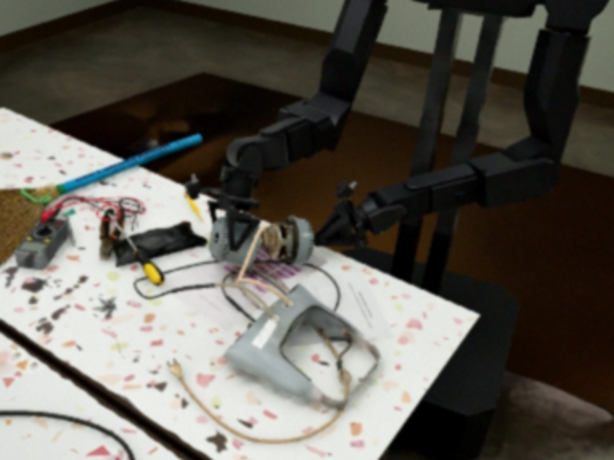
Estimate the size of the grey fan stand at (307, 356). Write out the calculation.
Real size ≈ 20.4 cm
Opposite edges: (258, 318), (356, 393)
Apparent size = √((356 − 258)² + (393 − 318)²) = 123 px
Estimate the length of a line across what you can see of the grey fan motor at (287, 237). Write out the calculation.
Real size ≈ 9.7 cm
Opposite edges: (284, 262), (290, 215)
Apparent size = √((290 − 284)² + (262 − 215)²) = 47 px
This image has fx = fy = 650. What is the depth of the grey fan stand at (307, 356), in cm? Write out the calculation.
Depth = focal length × real size ÷ apparent size = 650 × 20.4 ÷ 123 = 107.8 cm
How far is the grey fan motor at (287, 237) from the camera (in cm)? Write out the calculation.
Depth = focal length × real size ÷ apparent size = 650 × 9.7 ÷ 47 = 134.1 cm
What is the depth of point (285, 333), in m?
1.093
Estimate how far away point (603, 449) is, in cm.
192.4
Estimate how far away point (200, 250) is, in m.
1.402
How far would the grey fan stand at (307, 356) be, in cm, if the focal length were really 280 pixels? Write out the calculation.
Depth = focal length × real size ÷ apparent size = 280 × 20.4 ÷ 123 = 46.4 cm
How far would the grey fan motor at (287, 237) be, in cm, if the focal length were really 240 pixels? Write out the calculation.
Depth = focal length × real size ÷ apparent size = 240 × 9.7 ÷ 47 = 49.5 cm
